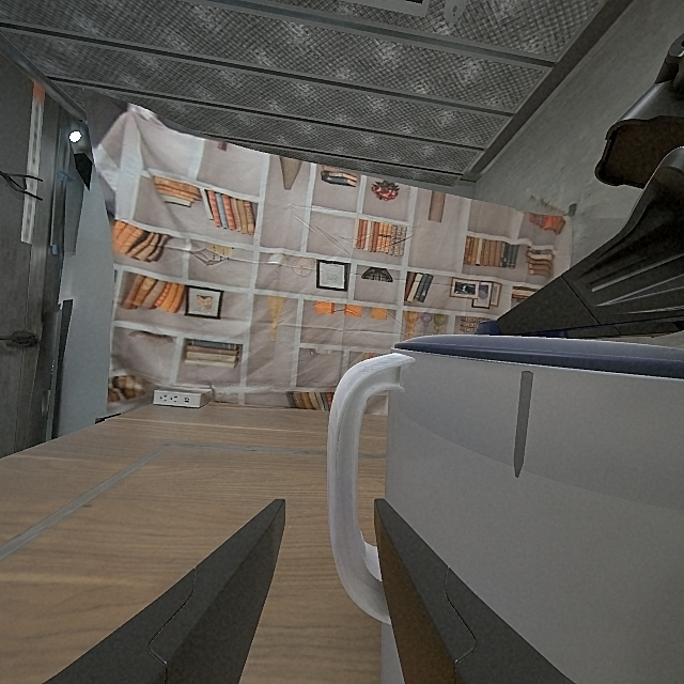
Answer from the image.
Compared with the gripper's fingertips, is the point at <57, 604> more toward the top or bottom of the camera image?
bottom
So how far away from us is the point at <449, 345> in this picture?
0.097 m
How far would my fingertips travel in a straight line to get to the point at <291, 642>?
0.216 m
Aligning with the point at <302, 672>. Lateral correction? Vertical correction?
0.026 m left / 0.188 m down
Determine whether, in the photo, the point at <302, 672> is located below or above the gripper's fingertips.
below
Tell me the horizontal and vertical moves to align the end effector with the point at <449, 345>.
0.056 m right / 0.067 m up
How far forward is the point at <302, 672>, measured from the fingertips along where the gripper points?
0.088 m
